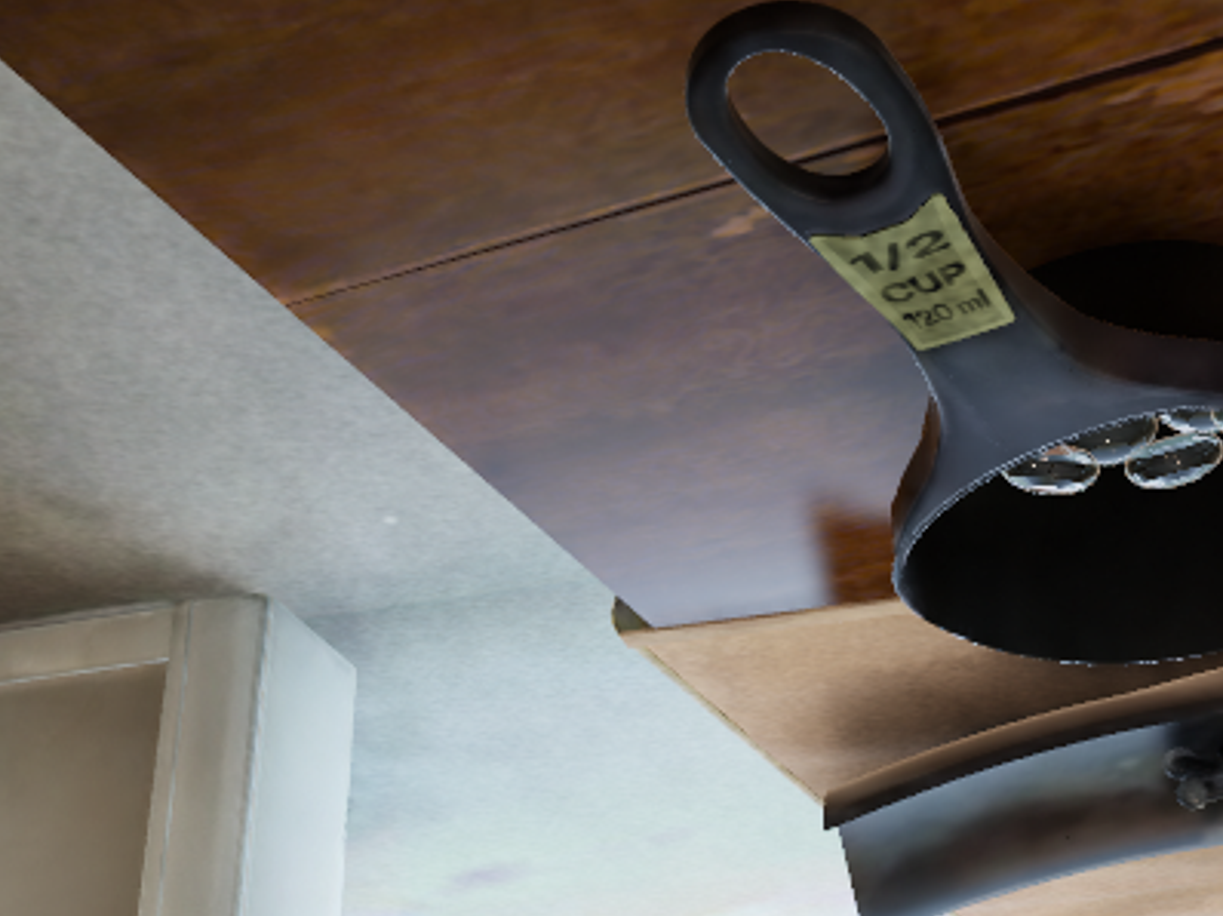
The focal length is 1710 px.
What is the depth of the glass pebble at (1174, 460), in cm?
28.8
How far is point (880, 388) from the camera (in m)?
0.297
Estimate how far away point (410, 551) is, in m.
1.966
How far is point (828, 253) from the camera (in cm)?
20.0
